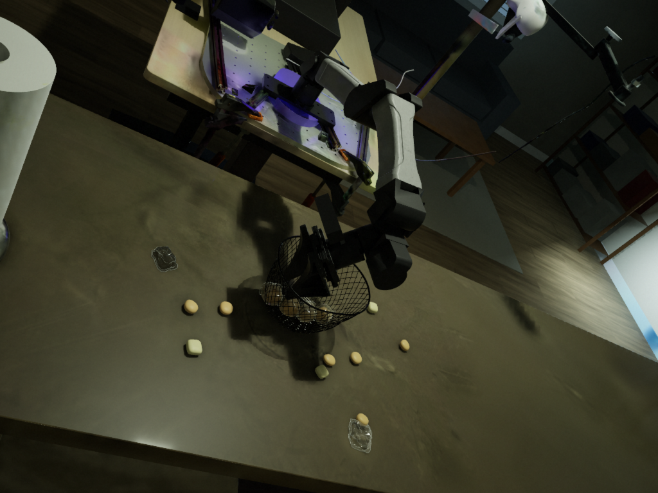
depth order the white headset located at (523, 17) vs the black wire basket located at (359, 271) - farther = The white headset
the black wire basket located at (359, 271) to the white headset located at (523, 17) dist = 0.780 m
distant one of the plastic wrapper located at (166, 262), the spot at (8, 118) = The plastic wrapper located at (166, 262)
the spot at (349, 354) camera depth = 1.075 m
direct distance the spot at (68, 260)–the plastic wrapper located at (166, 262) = 0.151 m
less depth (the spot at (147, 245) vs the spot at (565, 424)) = The spot at (147, 245)
